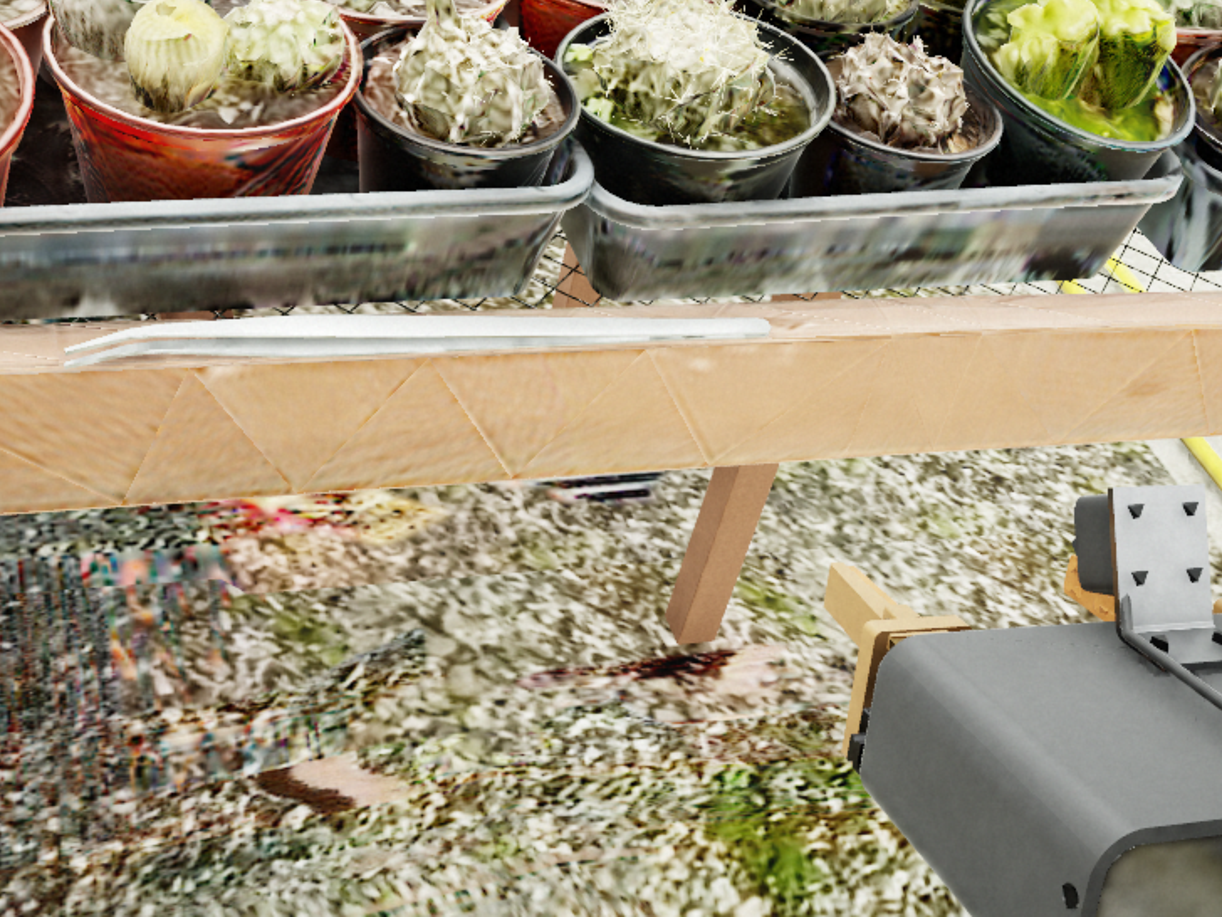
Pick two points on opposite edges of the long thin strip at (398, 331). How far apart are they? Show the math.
True size ≈ 23.2 cm
Endpoints: (70, 346), (740, 317)
Size in pixels = √((740 - 70)² + (346 - 317)²) = 671 px
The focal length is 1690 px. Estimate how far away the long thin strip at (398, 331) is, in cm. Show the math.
Depth = focal length × true size / size in pixels = 1690 × 23.2 / 671 = 58.4 cm
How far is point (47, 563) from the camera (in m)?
1.394
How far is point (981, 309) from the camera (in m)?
0.651
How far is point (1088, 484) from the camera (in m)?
1.758
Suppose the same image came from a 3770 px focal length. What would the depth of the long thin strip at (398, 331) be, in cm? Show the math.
Depth = focal length × true size / size in pixels = 3770 × 23.2 / 671 = 130.3 cm
